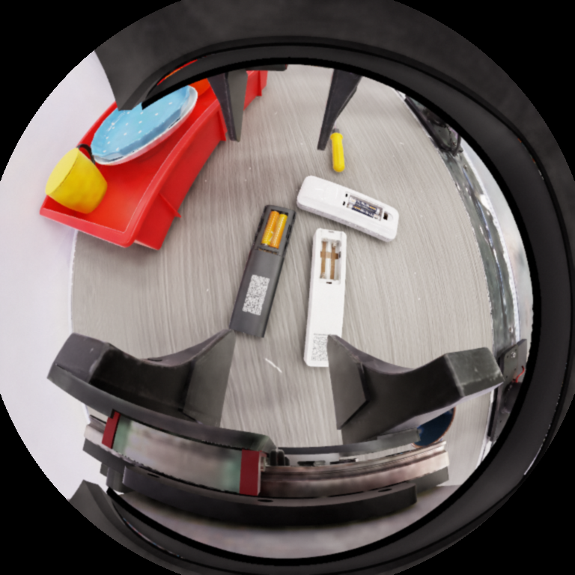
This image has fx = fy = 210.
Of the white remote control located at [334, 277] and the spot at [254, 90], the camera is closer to the white remote control located at [334, 277].
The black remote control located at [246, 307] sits 8.5 in from the camera.
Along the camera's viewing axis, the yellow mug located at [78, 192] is 7.2 in out.
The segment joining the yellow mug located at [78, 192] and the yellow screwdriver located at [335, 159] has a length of 15.5 in.
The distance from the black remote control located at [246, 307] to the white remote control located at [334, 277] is 4.0 in.
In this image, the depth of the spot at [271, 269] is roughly 8.8 in.
